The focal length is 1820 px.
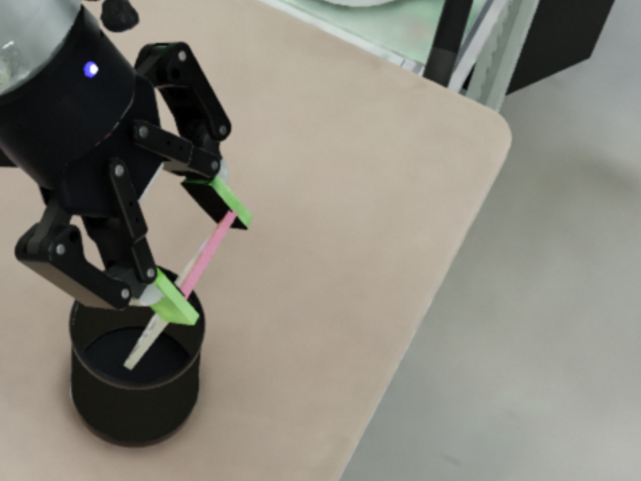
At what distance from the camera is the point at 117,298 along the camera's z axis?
2.931 feet

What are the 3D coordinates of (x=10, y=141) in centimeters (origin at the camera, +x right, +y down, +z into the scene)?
(-14.6, -4.6, 85.3)

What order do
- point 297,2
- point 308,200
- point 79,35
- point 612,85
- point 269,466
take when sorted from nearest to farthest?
1. point 79,35
2. point 269,466
3. point 308,200
4. point 297,2
5. point 612,85

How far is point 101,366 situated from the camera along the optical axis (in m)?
1.143

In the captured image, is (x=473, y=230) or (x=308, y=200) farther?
(x=473, y=230)

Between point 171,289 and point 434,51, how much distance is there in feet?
1.697

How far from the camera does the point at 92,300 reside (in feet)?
2.942

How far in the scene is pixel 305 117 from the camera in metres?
1.251

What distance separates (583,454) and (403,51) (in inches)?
31.26

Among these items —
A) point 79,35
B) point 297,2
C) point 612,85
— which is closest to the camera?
point 79,35

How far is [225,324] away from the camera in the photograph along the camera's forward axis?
117.2 cm

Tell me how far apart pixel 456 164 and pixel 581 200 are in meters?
1.027

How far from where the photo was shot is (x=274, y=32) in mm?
1281

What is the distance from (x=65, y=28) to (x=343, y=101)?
1.505 feet

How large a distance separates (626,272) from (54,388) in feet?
3.926

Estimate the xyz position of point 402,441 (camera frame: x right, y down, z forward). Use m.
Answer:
(0.093, 0.228, 2.074)

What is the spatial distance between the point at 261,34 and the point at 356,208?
0.497 feet

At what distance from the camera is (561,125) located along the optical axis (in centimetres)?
229.5

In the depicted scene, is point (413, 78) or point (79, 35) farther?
point (413, 78)

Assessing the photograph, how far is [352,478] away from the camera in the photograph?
2046mm

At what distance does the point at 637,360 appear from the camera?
215.3 cm

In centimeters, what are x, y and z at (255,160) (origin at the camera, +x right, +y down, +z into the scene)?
(-4.4, -5.4, 123.1)
